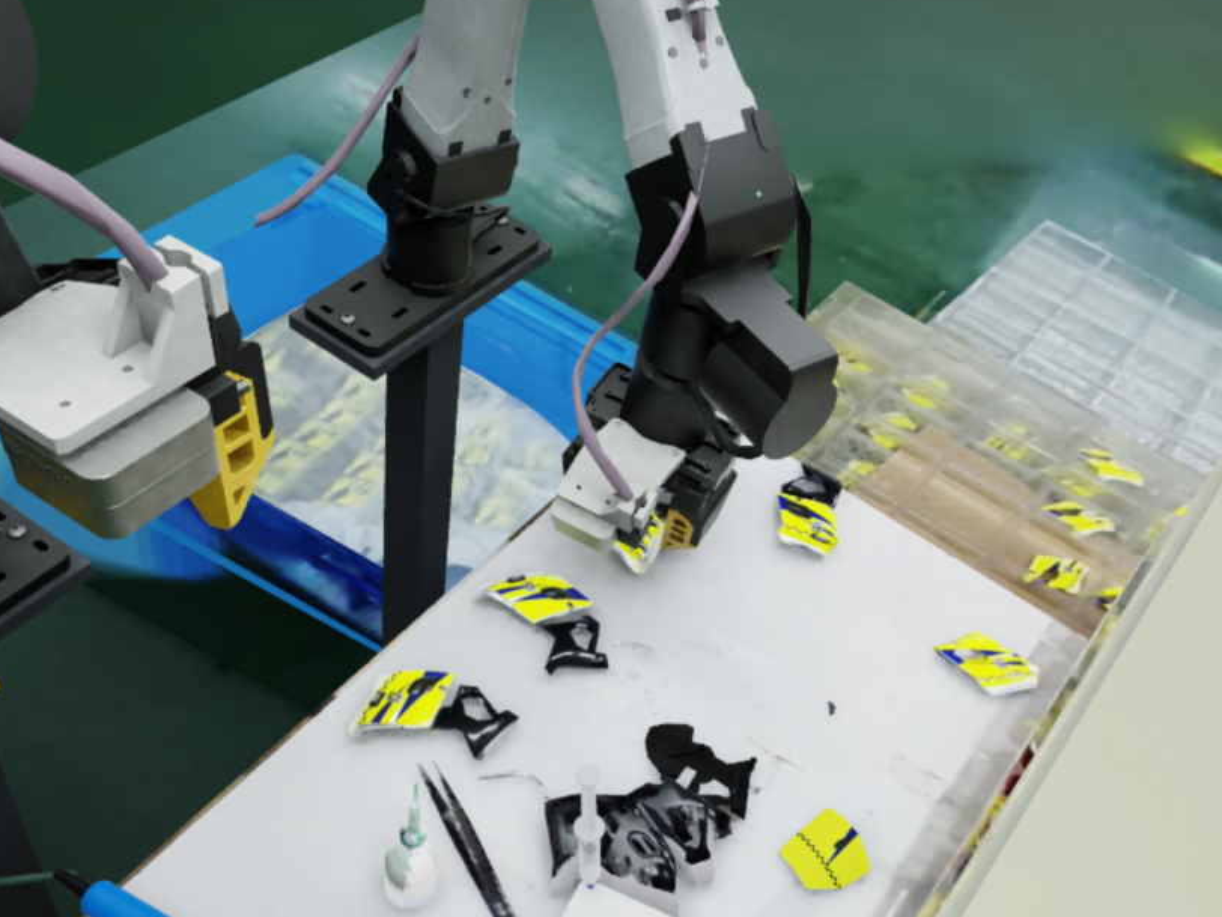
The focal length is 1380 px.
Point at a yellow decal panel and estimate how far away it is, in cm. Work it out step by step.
Pixel: (813, 856)
Endpoints: (804, 826), (849, 885)
Size in the image = sqrt((849 - 804)**2 + (885 - 826)**2) = 74 px
Actual size ~ 4.5 cm
Distance = focal length * actual size / size in the image = 1380 * 4.5 / 74 = 83.9 cm
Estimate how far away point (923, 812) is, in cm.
87.2
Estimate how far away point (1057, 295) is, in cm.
174.2
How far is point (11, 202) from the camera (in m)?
2.135
